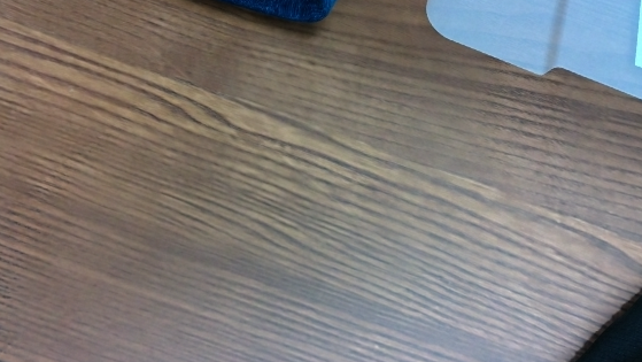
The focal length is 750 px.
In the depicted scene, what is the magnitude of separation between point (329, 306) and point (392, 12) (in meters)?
0.161

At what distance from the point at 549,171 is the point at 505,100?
0.138 feet

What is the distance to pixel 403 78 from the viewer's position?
0.374 meters

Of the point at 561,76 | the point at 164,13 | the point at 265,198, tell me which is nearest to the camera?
the point at 265,198

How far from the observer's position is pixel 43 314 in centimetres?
29.0

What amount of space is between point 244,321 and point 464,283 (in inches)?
3.91

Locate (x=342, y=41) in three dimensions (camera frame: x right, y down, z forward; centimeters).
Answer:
(1.1, -6.9, 37.5)

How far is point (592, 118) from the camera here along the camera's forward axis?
1.273ft

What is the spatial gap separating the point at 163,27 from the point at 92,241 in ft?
0.367

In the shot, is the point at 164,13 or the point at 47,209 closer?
the point at 47,209

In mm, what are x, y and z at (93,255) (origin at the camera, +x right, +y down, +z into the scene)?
(-92, 30, 304)

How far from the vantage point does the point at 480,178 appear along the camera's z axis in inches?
14.12

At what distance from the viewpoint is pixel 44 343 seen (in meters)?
0.286

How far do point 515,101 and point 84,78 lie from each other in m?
0.209

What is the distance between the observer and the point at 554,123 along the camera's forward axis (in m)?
0.382

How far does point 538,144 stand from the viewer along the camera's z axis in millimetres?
374

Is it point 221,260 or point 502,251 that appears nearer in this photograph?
point 221,260

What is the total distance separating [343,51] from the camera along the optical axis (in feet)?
1.225

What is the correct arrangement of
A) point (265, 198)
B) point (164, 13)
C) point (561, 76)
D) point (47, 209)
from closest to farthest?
point (47, 209), point (265, 198), point (164, 13), point (561, 76)

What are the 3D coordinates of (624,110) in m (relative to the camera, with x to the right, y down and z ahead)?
(0.157, -0.036, 0.395)

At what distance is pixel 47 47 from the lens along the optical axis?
0.339 m

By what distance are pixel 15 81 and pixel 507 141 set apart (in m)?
0.231

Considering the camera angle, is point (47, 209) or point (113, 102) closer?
point (47, 209)
